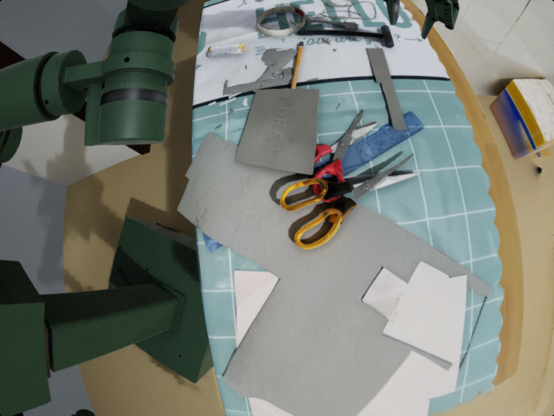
**Which is farther from the spot the photo was taken from, the point at (296,274) or the flat grey scrap seen at (288,55)?**
The flat grey scrap seen at (288,55).

**Which is farther from the spot the photo was taken from, the long grey strip seen at (398,119) or the point at (268,74)?**
The point at (268,74).

**Which is farther from the spot the photo was taken from, the point at (99,300) or the large white paper seen at (247,287)?**
The point at (99,300).

**Which is farther from the spot the photo was taken from, the grey embossed sheet seen at (283,113) or the white paper sheet seen at (419,305)?**
The grey embossed sheet.

**Which is farther from the spot the photo was taken from, the point at (359,332) or the point at (179,401)?**
The point at (179,401).

